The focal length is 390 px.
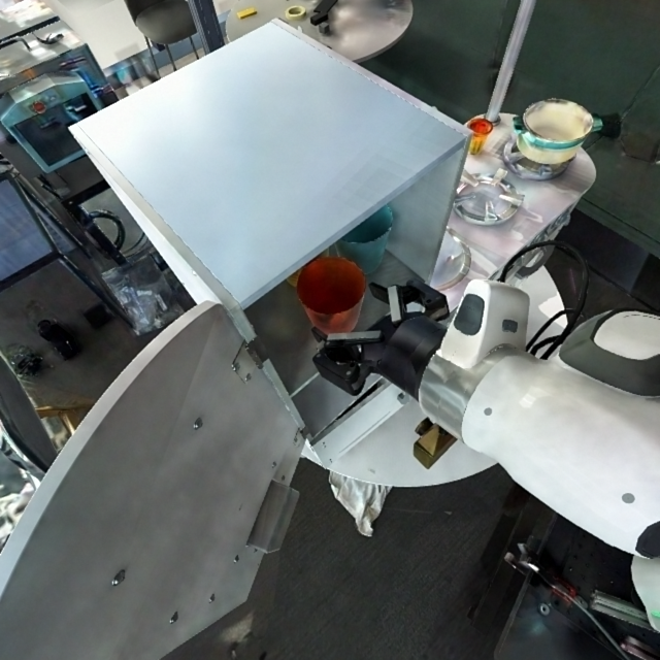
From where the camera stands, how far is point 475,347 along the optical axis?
290mm

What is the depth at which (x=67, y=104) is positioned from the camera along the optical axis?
4.343 ft

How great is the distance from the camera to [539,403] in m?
0.251

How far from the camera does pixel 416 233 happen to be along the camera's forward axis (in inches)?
18.70

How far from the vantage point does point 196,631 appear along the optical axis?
404 mm

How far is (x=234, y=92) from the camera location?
380 millimetres

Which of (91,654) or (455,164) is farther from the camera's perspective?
(455,164)

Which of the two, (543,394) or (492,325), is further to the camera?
(492,325)

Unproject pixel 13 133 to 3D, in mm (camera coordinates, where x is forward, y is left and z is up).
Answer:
(1284, 1041, 647)

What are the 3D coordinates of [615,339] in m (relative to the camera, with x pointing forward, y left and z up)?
(0.269, -0.197, -0.007)

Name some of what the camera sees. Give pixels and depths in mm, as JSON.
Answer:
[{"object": "red cup", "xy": [328, 304], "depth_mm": 517}, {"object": "cream pot", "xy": [556, 125], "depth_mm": 816}]

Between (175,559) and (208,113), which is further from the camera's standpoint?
(208,113)

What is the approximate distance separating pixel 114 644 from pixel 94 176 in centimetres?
179.2

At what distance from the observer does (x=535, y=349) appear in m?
0.332

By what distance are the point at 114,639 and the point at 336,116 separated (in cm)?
43.3

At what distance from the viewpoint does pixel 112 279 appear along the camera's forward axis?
6.307 ft

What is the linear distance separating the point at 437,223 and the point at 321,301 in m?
0.173

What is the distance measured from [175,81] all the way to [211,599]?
54.2 centimetres
